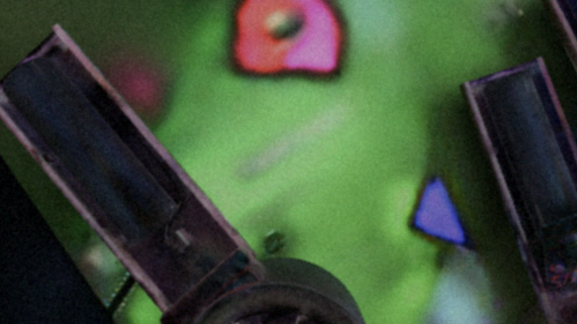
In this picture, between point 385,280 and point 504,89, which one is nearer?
point 504,89

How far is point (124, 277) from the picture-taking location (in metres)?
0.21

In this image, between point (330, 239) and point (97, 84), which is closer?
point (97, 84)

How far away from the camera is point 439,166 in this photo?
0.23 metres

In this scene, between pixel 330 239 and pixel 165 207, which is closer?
pixel 165 207

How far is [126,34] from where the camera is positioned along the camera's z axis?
20.7cm

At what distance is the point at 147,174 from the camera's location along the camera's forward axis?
0.520 feet

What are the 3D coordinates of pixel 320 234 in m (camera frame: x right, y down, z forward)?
(0.014, 0.032, 0.222)

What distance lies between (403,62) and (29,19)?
157 millimetres

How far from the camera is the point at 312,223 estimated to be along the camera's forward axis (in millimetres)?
221

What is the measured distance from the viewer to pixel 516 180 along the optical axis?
0.21m

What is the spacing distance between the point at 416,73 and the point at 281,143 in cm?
6.6

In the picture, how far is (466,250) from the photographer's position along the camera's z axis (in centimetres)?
22.9

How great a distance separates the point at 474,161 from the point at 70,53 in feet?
0.56

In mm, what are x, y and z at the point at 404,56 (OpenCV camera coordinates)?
(50, -45, 219)

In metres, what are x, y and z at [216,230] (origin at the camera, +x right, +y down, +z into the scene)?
(-0.023, 0.022, 0.163)

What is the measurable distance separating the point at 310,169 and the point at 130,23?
3.82 inches

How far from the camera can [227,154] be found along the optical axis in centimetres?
21.5

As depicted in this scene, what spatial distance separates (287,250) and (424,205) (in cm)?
6.4

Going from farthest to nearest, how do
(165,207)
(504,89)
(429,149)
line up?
(429,149), (504,89), (165,207)

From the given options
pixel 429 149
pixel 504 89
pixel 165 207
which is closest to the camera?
pixel 165 207

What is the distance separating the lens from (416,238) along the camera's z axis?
0.23m
